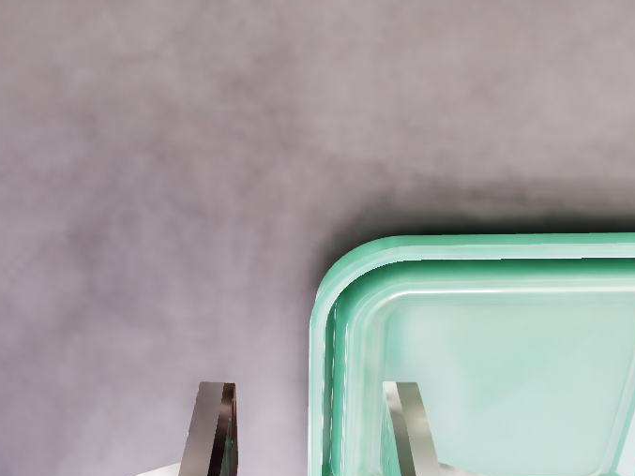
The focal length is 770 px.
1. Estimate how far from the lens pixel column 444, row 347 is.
17.2 centimetres
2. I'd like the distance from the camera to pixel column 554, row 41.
14.0 centimetres
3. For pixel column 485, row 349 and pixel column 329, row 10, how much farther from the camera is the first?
3.5 centimetres
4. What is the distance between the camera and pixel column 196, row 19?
13.8 centimetres
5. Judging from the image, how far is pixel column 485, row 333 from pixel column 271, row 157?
6.1 centimetres
